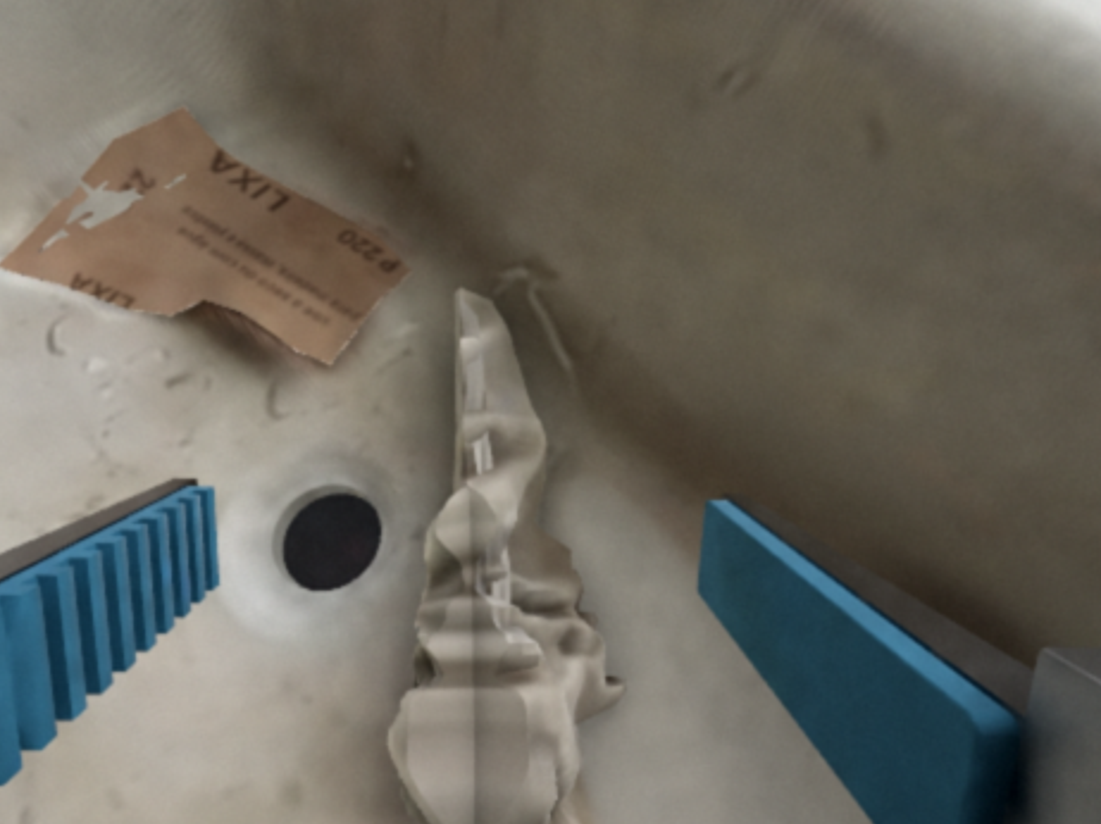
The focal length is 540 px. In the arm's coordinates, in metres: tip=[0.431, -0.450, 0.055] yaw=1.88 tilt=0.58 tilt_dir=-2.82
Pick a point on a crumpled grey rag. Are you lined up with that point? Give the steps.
Crumpled grey rag: pixel (482, 651)
Spot straight below the gripper: (470, 580)
Gap right in the picture ≈ 0.003 m
Gap up in the picture ≈ -0.016 m
Picture right, in the arm's axes = (cos(yaw), sin(yaw)) = (cos(1.88), sin(1.88)) = (-0.304, 0.953)
Picture up, in the arm's axes = (-sin(yaw), cos(yaw)) = (-0.953, -0.304)
Move = gap right * picture right + gap up * picture up = 0.003 * (-0.304, 0.953) + (-0.016) * (-0.953, -0.304) = (0.014, 0.008) m
Target = tip + move = (0.431, -0.450) + (0.014, 0.008) = (0.445, -0.442) m
Distance to move = sqrt(0.014^2 + 0.008^2) = 0.016 m
Lined up (within 0.02 m)? 0.016 < 0.02, so yes
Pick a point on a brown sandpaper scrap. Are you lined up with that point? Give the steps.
Brown sandpaper scrap: pixel (239, 222)
Spot straight below the gripper: (470, 580)
Gap right in the picture ≈ -0.104 m
Gap up in the picture ≈ 0.148 m
Picture right, in the arm's axes = (cos(yaw), sin(yaw)) = (cos(1.88), sin(1.88)) = (-0.304, 0.953)
Picture up, in the arm's axes = (-sin(yaw), cos(yaw)) = (-0.953, -0.304)
Move = gap right * picture right + gap up * picture up = -0.104 * (-0.304, 0.953) + 0.148 * (-0.953, -0.304) = (-0.109, -0.144) m
Target = tip + move = (0.431, -0.450) + (-0.109, -0.144) = (0.322, -0.594) m
Distance to move = sqrt((-0.109)^2 + (-0.144)^2) = 0.181 m
Lined up (within 0.02 m)? 0.181 >= 0.02, so no
